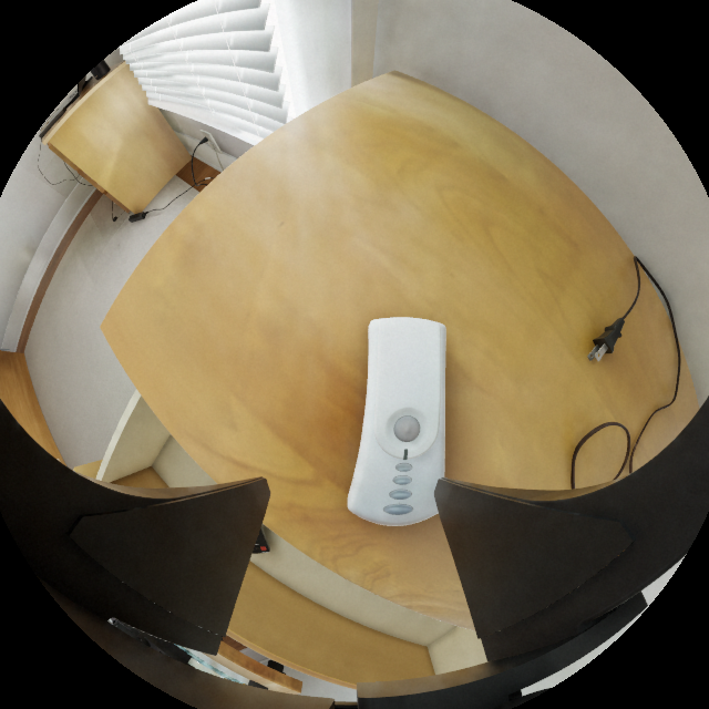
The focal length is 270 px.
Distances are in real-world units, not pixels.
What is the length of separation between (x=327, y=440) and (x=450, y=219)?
0.633 feet

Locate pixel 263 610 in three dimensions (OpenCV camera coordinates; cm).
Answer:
(-14.2, 39.9, 26.1)

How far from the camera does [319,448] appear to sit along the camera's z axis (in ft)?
0.565

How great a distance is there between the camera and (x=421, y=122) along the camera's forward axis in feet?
0.657

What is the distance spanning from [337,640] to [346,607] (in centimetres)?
7.8

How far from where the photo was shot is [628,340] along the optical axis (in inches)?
7.14

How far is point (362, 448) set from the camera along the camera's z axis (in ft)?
0.471

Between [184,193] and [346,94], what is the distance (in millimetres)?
1317

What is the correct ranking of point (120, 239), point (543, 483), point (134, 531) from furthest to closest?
point (120, 239) > point (543, 483) > point (134, 531)

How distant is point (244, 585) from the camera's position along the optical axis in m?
0.290

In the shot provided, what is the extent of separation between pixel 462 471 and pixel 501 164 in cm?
29.1

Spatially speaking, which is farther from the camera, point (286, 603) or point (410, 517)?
point (286, 603)

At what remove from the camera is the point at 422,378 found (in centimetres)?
14.4

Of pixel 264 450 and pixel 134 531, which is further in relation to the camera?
pixel 264 450

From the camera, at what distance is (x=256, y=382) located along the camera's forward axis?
17.6 centimetres

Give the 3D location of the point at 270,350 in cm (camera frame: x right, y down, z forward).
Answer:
(-5.8, -0.3, 17.8)

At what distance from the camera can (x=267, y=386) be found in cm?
17.6
